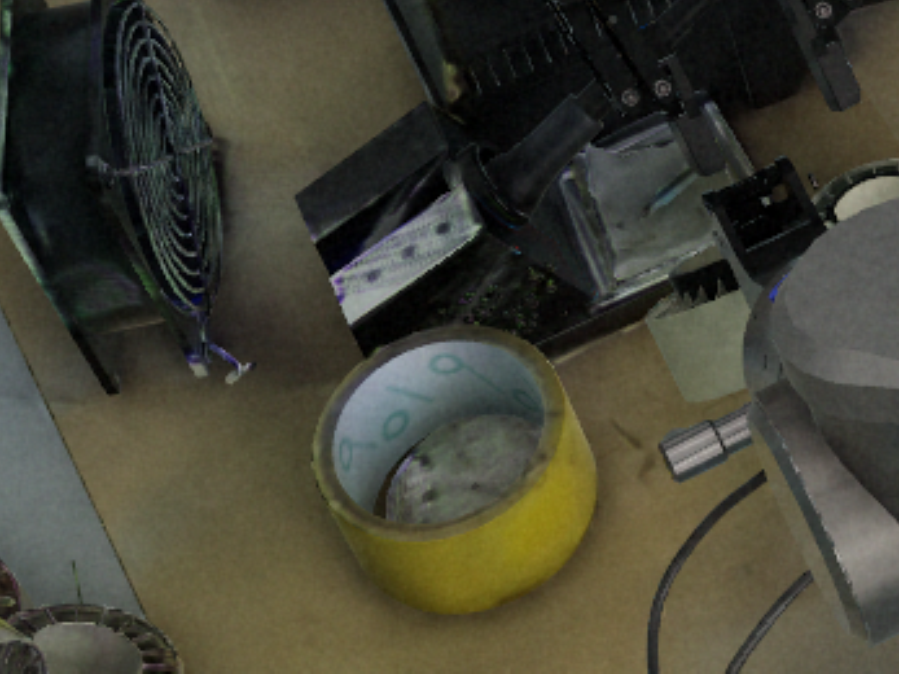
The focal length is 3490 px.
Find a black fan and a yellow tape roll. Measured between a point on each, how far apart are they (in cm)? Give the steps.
Black fan: at (117, 216), depth: about 119.7 cm
Yellow tape roll: at (374, 436), depth: about 121.6 cm
Gap in the image plane: about 11.5 cm
Depth gap = 121.6 - 119.7 = 1.9 cm
Distance = sqrt(gap in the image plane^2 + depth gap^2) = sqrt(11.5^2 + 1.9^2) = 11.7 cm
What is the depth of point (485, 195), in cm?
120.4
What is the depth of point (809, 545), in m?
0.74
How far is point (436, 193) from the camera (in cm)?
122.7
